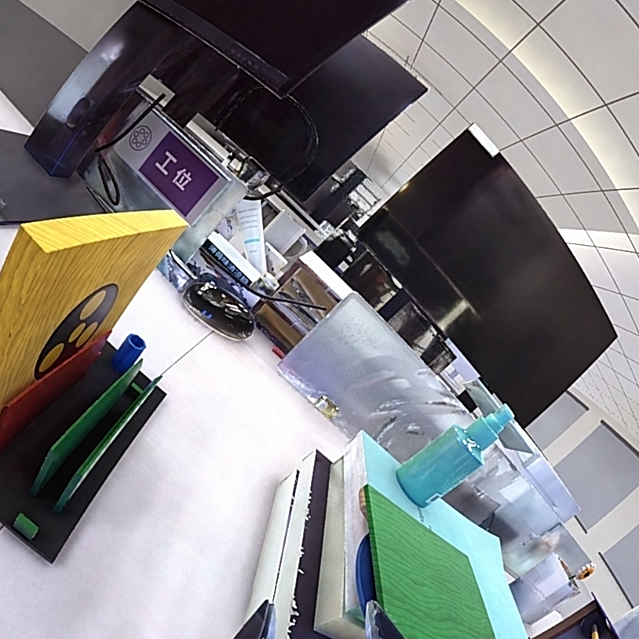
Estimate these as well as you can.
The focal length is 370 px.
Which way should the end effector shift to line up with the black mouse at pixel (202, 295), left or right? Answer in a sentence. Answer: In the photo, the black mouse is found to the left of the gripper.
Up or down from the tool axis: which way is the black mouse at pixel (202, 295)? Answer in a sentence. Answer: In the gripper frame, the vertical direction toward the black mouse at pixel (202, 295) is up.
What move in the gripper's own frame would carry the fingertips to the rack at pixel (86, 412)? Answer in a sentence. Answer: My fingers reach the rack once I move 12.1 centimetres to the left, 3.2 centimetres up and 8.2 centimetres forward.
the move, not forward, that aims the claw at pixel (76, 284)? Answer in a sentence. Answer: To line the gripper up with pixel (76, 284), it should move 10.0 centimetres to the left and 9.7 centimetres up.
